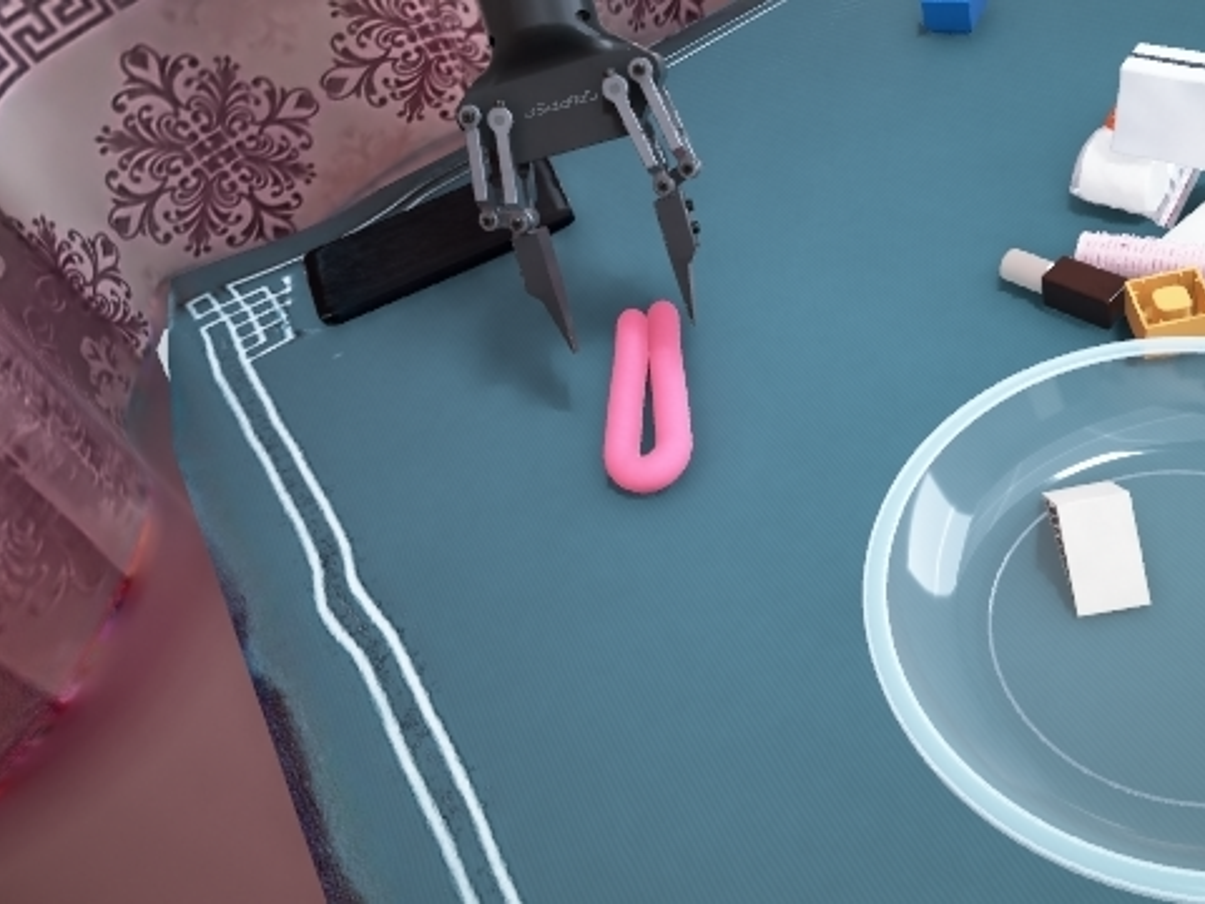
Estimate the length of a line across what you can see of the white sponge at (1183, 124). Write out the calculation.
True span ≈ 5.0 cm
Endpoints: (1175, 165), (1197, 53)
Span in the image = √((1197 − 1175)² + (165 − 53)²) = 114 px
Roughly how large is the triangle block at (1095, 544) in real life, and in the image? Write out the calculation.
True span ≈ 5.2 cm
Endpoints: (1084, 485), (1109, 610)
Span in the image = √((1109 − 1084)² + (610 − 485)²) = 127 px
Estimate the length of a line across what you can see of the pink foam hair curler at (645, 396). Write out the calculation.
True span ≈ 3.9 cm
Endpoints: (610, 396), (687, 396)
Span in the image = 687 − 610 = 77 px
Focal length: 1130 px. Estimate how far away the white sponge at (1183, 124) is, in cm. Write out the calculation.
Depth = focal length × true span / span in the image = 1130 × 5.0 / 114 = 49.6 cm
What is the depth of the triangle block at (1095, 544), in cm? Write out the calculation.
Depth = focal length × true span / span in the image = 1130 × 5.2 / 127 = 46.3 cm
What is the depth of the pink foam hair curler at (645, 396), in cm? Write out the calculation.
Depth = focal length × true span / span in the image = 1130 × 3.9 / 77 = 57.2 cm
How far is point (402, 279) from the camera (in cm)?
66.8
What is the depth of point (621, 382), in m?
0.553
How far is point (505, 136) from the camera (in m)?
0.487
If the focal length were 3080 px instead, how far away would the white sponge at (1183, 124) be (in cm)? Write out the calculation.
Depth = focal length × true span / span in the image = 3080 × 5.0 / 114 = 135.1 cm
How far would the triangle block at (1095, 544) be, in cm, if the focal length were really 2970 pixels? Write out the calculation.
Depth = focal length × true span / span in the image = 2970 × 5.2 / 127 = 121.6 cm
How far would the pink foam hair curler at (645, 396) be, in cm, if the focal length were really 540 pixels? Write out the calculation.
Depth = focal length × true span / span in the image = 540 × 3.9 / 77 = 27.4 cm
